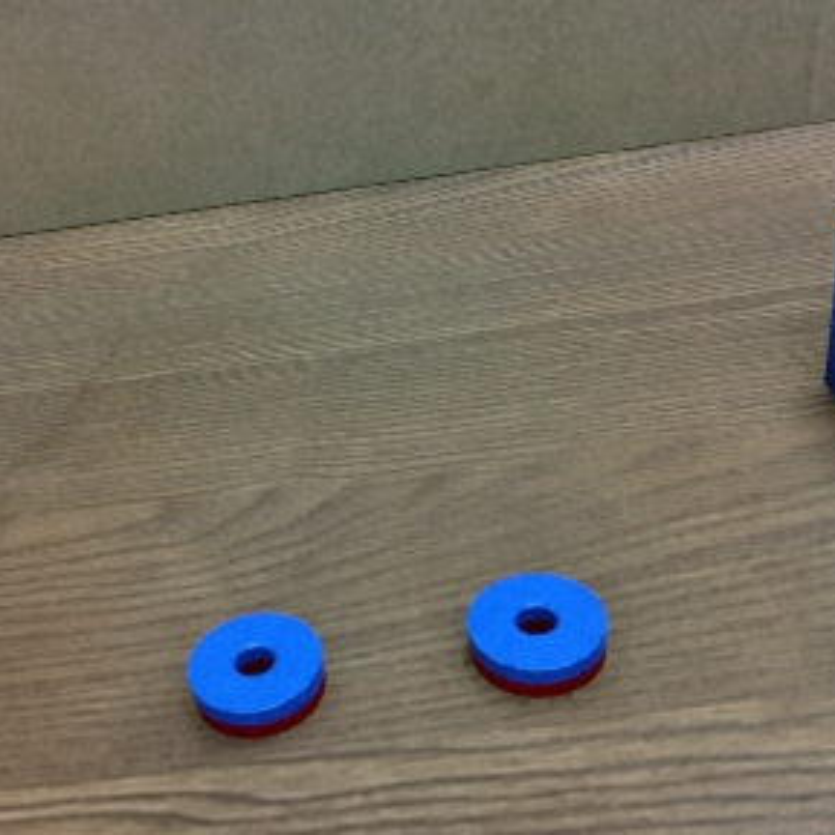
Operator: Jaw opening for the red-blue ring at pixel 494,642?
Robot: About 1.5 inches
